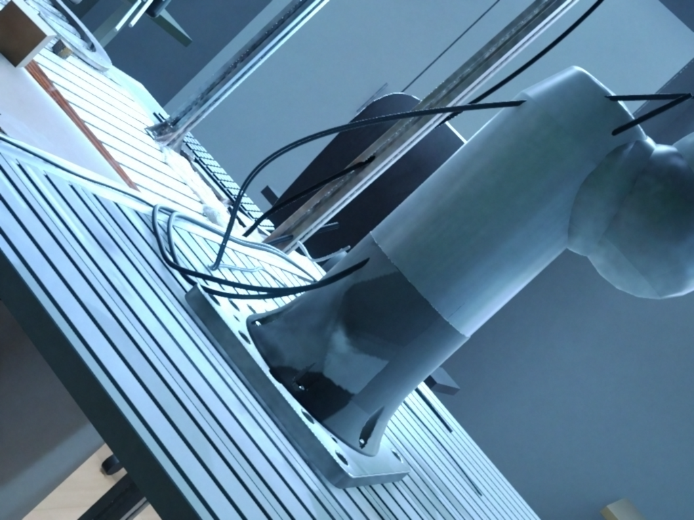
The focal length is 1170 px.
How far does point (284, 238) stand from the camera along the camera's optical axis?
1553mm

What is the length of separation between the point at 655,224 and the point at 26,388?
0.89 m

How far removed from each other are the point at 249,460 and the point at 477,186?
315 mm

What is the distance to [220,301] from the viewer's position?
1.04 m

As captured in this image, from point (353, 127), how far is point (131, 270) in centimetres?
24.3

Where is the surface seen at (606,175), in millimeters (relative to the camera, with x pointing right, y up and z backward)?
(216, 70, -975)

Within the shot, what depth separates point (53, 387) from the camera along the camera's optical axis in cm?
157.5

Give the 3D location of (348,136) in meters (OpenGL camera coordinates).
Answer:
(0.004, 0.283, -2.684)

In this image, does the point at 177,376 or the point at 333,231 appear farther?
the point at 333,231

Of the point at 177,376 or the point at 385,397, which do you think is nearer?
the point at 177,376

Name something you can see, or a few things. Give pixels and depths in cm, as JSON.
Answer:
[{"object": "crumpled white sheet", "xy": [175, 161], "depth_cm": 187.7}]

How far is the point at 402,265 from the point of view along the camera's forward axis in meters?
1.00

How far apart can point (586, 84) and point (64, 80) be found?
3.023 feet

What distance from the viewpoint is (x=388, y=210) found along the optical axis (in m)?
2.63

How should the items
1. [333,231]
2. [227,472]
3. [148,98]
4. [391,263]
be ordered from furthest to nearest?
[333,231], [148,98], [391,263], [227,472]

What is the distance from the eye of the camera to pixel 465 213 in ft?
3.25

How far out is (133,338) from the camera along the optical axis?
83.0cm

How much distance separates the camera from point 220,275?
3.923 feet
